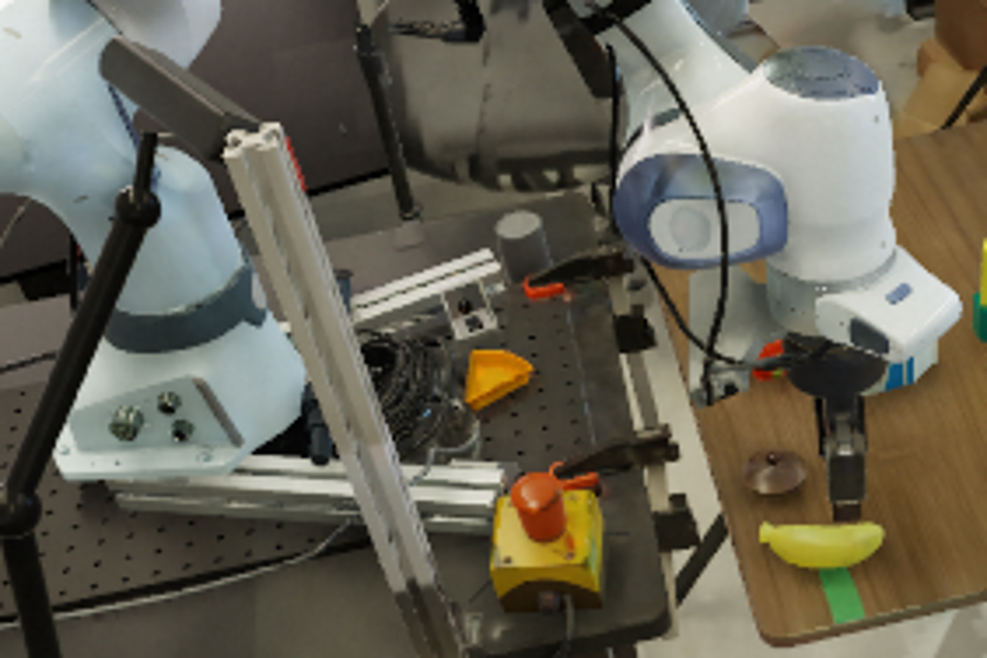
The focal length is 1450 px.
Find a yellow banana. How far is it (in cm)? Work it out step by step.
Position in the image: (848, 544)
Edges: (770, 543), (878, 547)
Span in the image = √((878 − 770)² + (547 − 543)²) = 108 px
Physical span ≈ 8.4 cm
Depth = focal length × physical span / span in the image = 1450 × 8.4 / 108 = 112.8 cm
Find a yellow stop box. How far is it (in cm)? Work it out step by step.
Position in the image: (530, 561)
Edges: (549, 472), (549, 616)
Span in the image = 616 − 472 = 144 px
Physical span ≈ 11.0 cm
Depth = focal length × physical span / span in the image = 1450 × 11.0 / 144 = 110.8 cm
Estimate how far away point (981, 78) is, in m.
1.53
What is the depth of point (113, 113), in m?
1.00
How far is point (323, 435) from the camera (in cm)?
119.6
